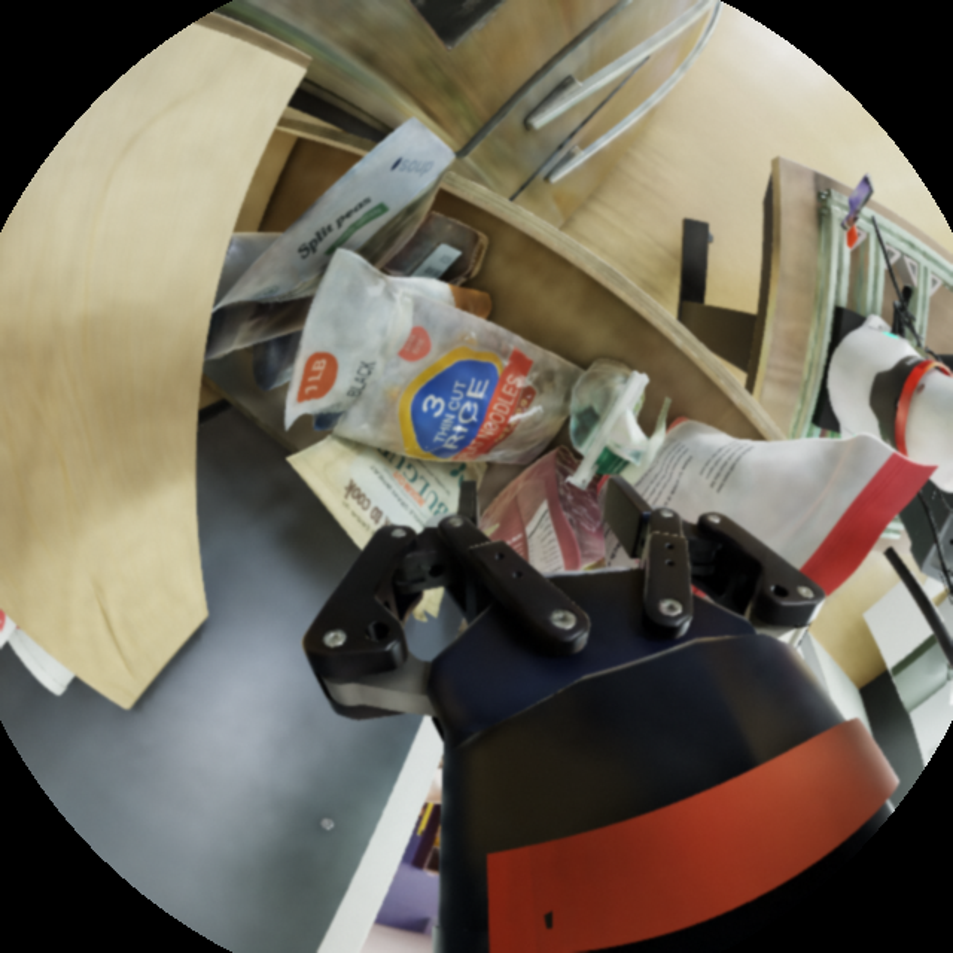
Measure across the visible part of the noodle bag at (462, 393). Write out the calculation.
True size ~ 12.3 cm
Edge pixels: (436, 460), (491, 322)
Size in the image = sqrt((491 - 436)**2 + (460 - 322)**2) = 149 px
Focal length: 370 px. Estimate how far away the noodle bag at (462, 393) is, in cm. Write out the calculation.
Distance from the camera = focal length * true size / size in the image = 370 * 12.3 / 149 = 30.5 cm
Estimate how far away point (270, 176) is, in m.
0.292
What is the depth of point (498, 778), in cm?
3.5
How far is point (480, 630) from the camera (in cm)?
7.8
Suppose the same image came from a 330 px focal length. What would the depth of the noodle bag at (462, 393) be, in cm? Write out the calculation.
Distance from the camera = focal length * true size / size in the image = 330 * 12.3 / 149 = 27.2 cm
